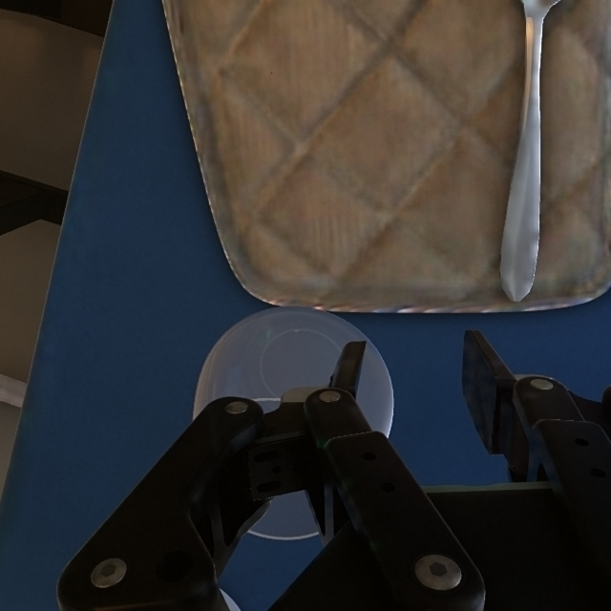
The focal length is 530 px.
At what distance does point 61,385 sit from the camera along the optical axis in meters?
0.339

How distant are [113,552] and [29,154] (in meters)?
1.331

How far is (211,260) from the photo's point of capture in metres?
0.298

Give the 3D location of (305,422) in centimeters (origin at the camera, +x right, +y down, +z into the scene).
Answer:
(0.0, 2.7, 12.4)

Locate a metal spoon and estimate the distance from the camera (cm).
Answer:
[519,204], 25.2 cm

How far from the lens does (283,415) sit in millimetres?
127

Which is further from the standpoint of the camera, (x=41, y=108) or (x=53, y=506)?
(x=41, y=108)

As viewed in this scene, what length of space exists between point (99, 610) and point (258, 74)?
0.234 m

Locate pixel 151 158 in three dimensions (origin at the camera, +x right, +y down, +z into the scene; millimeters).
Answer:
(-82, -77, 282)

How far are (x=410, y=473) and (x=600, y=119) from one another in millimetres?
224

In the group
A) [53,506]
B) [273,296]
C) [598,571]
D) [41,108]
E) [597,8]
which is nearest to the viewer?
[598,571]

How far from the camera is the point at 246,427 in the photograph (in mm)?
114

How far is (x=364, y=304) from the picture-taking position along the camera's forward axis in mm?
288

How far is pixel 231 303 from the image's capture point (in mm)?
306

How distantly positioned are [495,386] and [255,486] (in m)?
0.063

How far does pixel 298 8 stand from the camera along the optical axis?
240 millimetres

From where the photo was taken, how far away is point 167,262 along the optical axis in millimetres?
302

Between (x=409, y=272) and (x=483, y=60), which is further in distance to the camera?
(x=409, y=272)
